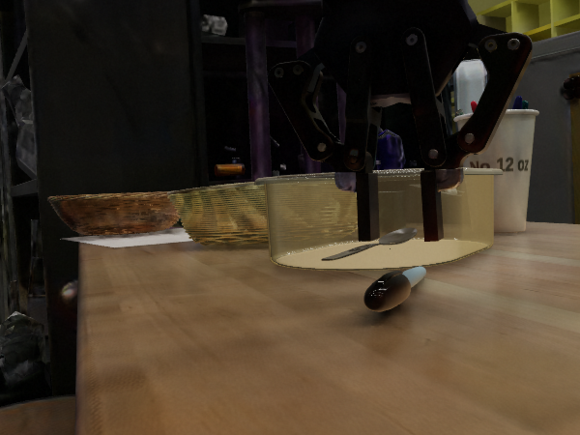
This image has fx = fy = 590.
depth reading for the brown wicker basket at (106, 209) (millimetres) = 854
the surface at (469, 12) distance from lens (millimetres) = 290
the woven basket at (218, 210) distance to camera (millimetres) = 622
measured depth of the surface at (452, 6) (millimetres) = 290
